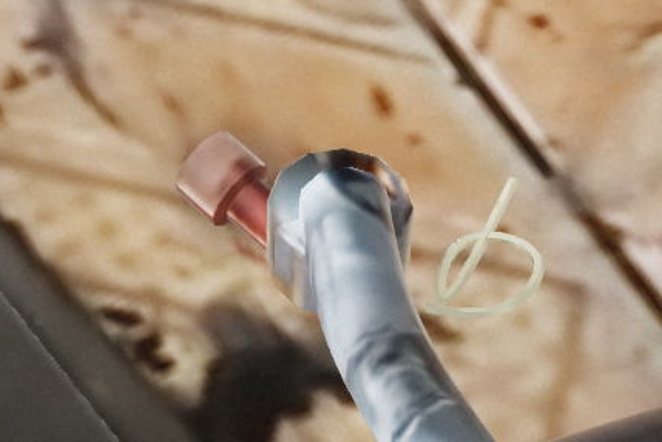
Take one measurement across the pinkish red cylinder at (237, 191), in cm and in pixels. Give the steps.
Actual size: about 1.4 cm
Edge pixels: (211, 222), (263, 162)
Size in pixels = sqrt((263 - 211)^2 + (222 - 162)^2) = 79 px
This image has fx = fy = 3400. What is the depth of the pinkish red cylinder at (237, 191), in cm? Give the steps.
Depth = focal length * actual size / size in pixels = 3400 * 1.4 / 79 = 60.3 cm
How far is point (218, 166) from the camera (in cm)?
59.7
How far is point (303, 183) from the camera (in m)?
0.513
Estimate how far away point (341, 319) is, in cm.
48.1
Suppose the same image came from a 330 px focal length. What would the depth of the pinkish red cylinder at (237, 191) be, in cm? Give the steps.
Depth = focal length * actual size / size in pixels = 330 * 1.4 / 79 = 5.8 cm
